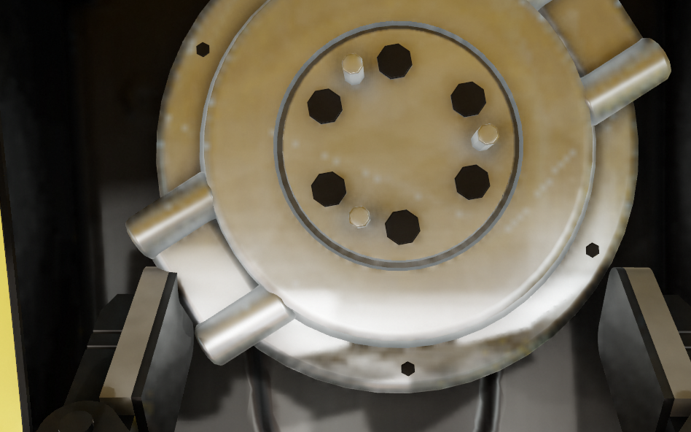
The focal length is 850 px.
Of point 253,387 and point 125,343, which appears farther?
point 253,387

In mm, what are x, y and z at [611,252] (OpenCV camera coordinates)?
(51, 7, 162)

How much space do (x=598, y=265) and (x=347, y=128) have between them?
0.180 ft

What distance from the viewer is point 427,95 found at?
0.154 metres

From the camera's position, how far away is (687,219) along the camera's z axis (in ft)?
0.588

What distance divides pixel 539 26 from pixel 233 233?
68mm

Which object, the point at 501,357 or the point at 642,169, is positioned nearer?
the point at 501,357

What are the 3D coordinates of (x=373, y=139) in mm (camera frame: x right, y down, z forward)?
(5, -14, 154)

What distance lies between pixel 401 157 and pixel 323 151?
0.047ft

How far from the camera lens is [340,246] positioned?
15.7cm

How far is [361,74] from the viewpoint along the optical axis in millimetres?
149

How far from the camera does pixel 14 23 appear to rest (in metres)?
0.171

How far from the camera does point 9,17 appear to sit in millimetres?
170

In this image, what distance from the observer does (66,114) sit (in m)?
0.198

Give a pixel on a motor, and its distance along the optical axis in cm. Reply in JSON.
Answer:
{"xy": [435, 189], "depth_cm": 15.4}

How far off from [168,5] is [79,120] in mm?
35

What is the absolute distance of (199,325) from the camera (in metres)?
0.160

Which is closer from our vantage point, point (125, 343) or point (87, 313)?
point (125, 343)
